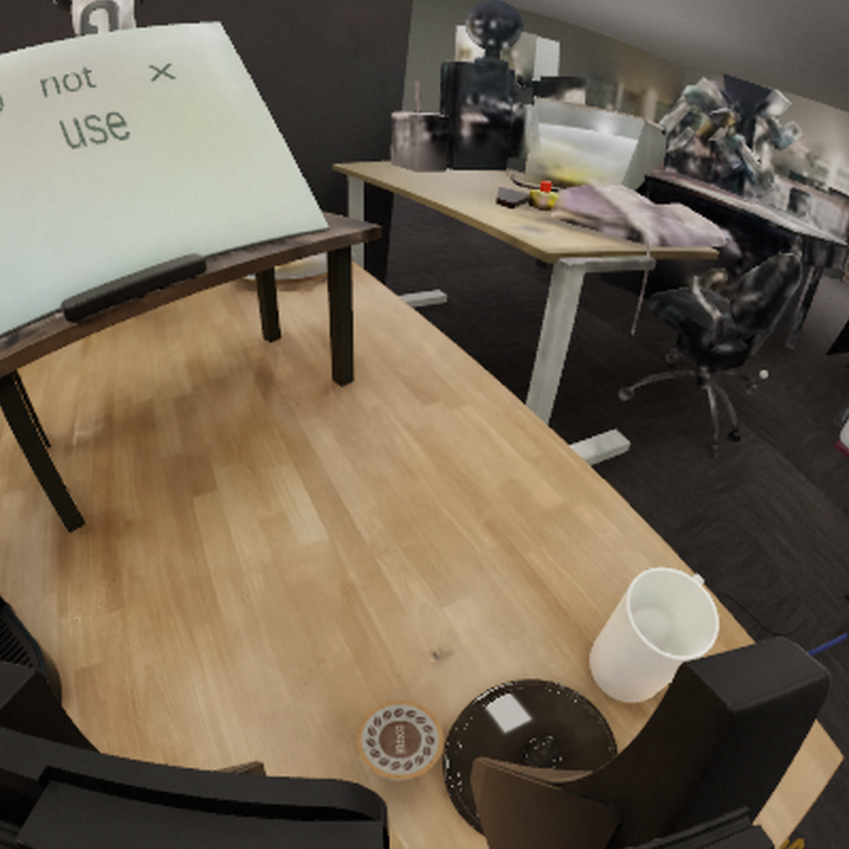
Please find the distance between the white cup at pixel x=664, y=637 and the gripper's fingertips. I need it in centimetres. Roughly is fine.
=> 30 cm
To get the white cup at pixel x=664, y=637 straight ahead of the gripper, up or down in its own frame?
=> down
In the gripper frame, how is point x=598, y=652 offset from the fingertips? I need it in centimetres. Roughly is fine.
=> right by 17 cm, down by 8 cm and forward by 16 cm
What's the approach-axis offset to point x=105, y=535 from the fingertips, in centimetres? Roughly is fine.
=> 29 cm
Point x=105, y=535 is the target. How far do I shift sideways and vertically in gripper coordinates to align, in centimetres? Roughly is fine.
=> left by 25 cm and down by 4 cm
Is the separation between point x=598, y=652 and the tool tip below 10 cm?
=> no
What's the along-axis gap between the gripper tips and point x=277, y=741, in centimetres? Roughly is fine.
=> 13 cm
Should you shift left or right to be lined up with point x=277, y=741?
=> left
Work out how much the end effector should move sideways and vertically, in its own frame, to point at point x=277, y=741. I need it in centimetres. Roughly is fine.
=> left by 6 cm and down by 13 cm
